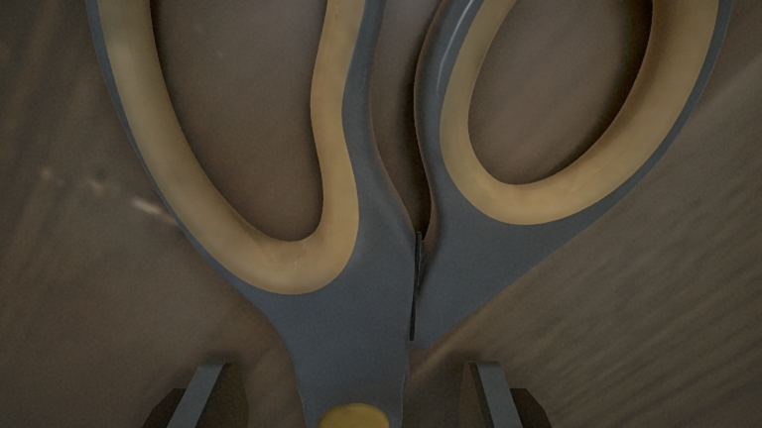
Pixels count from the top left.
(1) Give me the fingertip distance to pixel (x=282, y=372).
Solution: 20 millimetres.
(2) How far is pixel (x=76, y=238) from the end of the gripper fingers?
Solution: 66 millimetres.
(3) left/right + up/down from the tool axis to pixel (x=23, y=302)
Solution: 72 millimetres to the left; 20 millimetres up.
